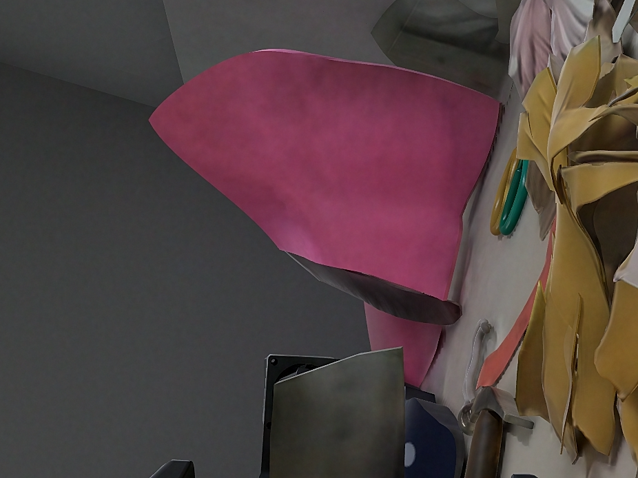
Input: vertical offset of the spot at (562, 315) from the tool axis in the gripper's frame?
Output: The gripper's vertical error to the spot at (562, 315), expressed in its own frame, is 6.9 in down.
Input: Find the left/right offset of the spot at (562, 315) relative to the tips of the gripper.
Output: Probably 4.1 in to the right.
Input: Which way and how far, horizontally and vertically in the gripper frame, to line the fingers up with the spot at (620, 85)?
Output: The alignment correction needed for the spot at (620, 85) in the end effector's frame is 5.7 in to the right and 3.0 in down.
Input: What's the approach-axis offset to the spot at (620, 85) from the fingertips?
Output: I'd say 16.1 in.
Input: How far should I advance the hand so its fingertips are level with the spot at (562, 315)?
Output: Roughly 12.4 in ahead of the tips.
